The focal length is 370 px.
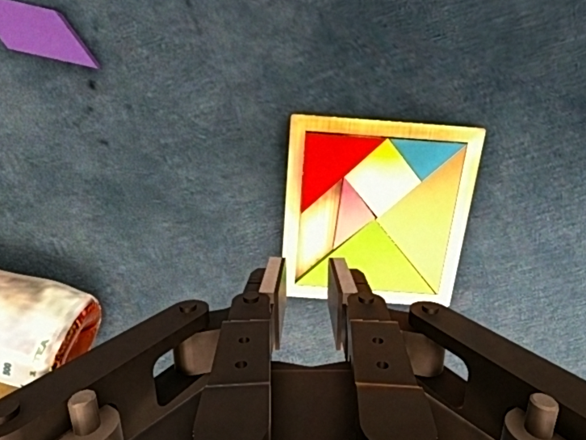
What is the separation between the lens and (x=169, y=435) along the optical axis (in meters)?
0.066

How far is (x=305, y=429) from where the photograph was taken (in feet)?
0.221

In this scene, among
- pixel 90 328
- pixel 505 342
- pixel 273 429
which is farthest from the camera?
pixel 90 328

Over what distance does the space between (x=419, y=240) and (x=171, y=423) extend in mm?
198

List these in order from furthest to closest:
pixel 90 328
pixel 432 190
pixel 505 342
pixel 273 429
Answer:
pixel 90 328
pixel 432 190
pixel 505 342
pixel 273 429

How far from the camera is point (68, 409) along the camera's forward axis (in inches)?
2.94

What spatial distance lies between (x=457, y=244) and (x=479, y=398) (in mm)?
162

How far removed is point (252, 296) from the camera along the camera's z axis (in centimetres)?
11.4

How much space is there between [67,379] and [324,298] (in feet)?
0.602

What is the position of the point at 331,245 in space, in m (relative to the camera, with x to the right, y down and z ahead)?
(0.026, 0.018, 0.245)

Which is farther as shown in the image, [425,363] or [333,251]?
[333,251]

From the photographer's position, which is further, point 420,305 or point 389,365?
point 420,305

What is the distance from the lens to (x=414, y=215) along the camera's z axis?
0.232 metres

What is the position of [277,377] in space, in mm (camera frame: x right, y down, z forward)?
(-3, 35, 81)

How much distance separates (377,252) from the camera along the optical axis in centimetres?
23.8

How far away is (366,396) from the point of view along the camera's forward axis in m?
0.064

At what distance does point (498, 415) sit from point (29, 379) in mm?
236

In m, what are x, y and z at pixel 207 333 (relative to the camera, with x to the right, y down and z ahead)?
(-0.025, 0.033, 0.107)

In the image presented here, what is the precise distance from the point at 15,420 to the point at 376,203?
19.8cm

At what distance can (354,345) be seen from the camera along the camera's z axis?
0.083m

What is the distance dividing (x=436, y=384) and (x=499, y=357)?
0.084 ft

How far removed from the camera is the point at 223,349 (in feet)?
0.267

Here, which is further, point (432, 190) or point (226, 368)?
point (432, 190)
